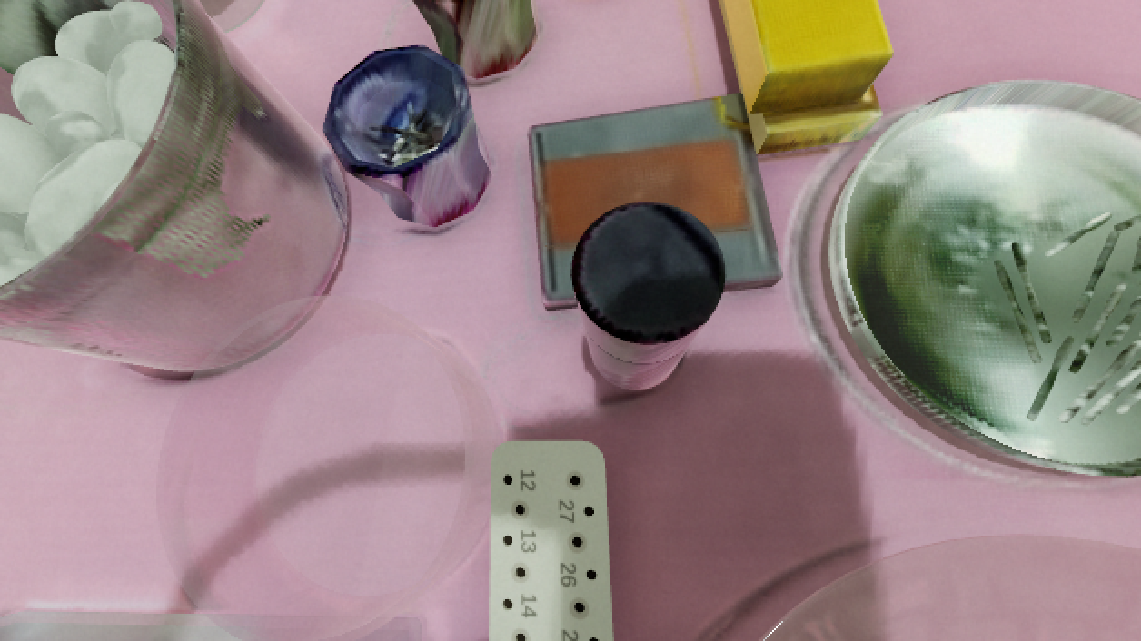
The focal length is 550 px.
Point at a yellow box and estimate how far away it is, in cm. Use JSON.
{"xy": [811, 15], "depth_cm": 10.5}
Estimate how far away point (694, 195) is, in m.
0.117
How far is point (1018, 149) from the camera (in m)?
0.113
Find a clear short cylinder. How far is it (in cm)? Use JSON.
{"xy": [266, 525], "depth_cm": 11.8}
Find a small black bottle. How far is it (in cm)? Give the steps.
Location: (633, 258)
Edges: (576, 248), (701, 331)
Size in pixels = sqrt((701 - 576)^2 + (331 - 248)^2) = 150 px
Actual size: about 1.8 cm
Distance = focal length * actual size / size in pixels = 550 * 1.8 / 150 = 6.6 cm
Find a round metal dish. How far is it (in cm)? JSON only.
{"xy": [1085, 164], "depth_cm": 11.0}
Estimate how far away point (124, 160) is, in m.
0.100
